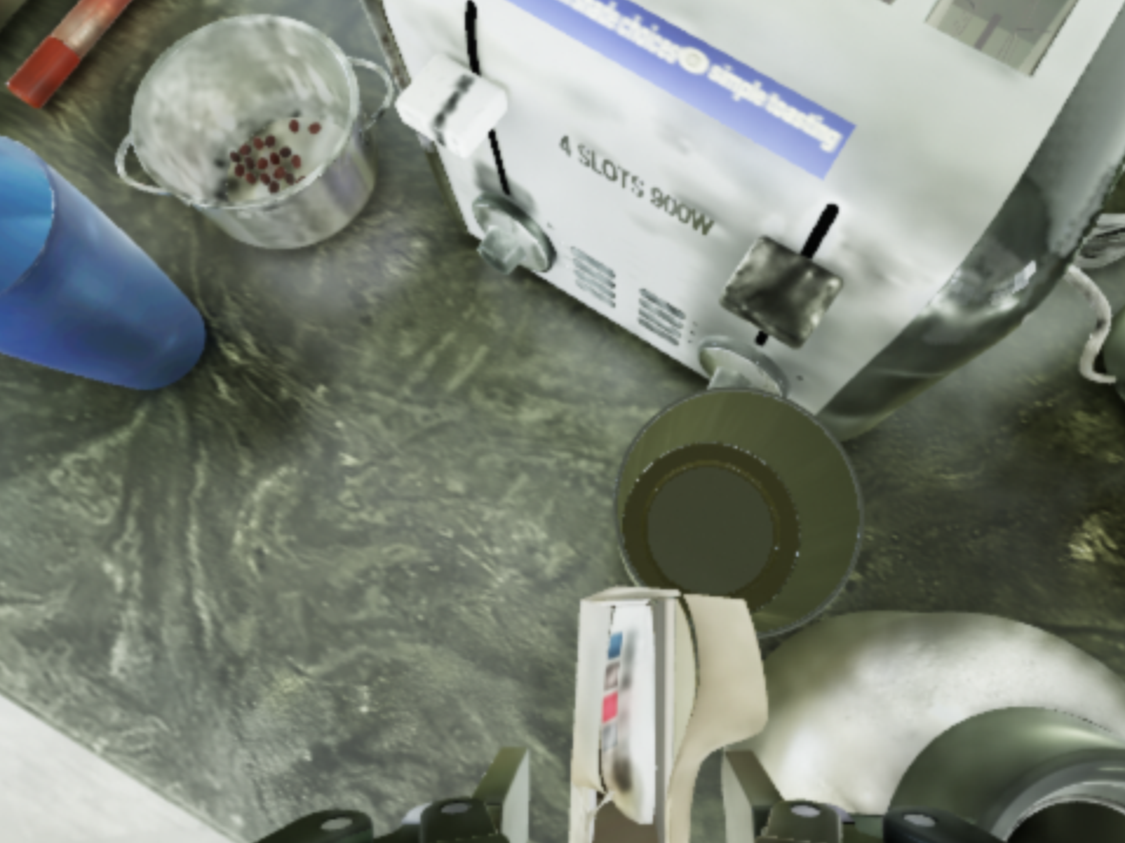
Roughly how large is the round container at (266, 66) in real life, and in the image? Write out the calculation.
True size ~ 12.2 cm
Edge pixels: (213, 222), (312, 28)
Size in pixels = sqrt((312 - 213)**2 + (222 - 28)**2) = 218 px
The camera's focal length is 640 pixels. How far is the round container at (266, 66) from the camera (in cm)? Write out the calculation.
Distance from the camera = focal length * true size / size in pixels = 640 * 12.2 / 218 = 35.8 cm
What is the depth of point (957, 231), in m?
0.190
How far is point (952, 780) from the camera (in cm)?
18.8
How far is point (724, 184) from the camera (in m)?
0.214
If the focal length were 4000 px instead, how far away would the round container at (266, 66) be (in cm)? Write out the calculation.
Distance from the camera = focal length * true size / size in pixels = 4000 * 12.2 / 218 = 223.9 cm
